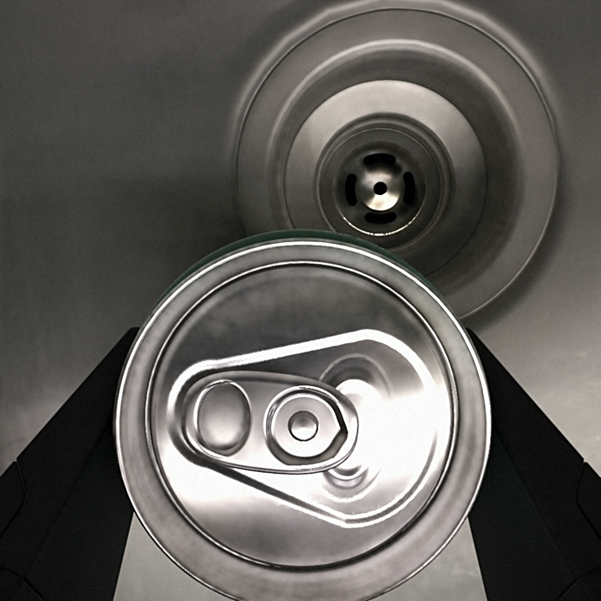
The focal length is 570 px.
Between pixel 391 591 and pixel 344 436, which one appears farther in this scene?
pixel 391 591

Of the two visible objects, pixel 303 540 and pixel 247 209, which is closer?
pixel 303 540

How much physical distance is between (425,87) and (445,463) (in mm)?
182

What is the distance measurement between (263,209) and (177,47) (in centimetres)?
6.2

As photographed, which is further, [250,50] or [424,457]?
[250,50]

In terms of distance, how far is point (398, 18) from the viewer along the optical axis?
0.655 ft

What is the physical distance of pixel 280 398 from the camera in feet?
0.27

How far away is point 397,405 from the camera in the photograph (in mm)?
84

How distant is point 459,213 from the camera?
235mm

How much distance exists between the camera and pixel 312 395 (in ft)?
0.27

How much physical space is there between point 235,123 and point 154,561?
0.16 m

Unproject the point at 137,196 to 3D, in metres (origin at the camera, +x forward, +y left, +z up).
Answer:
(0.202, 0.057, 0.037)

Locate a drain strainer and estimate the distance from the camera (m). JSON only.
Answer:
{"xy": [378, 170], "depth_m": 0.249}

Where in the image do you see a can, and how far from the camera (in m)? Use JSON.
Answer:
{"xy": [363, 453], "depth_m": 0.084}

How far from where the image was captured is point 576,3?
0.20 metres

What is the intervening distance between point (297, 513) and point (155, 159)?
0.495 feet

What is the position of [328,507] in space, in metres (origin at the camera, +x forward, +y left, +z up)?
(0.084, -0.004, -0.030)

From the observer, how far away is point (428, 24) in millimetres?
200

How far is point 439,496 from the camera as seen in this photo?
0.09m
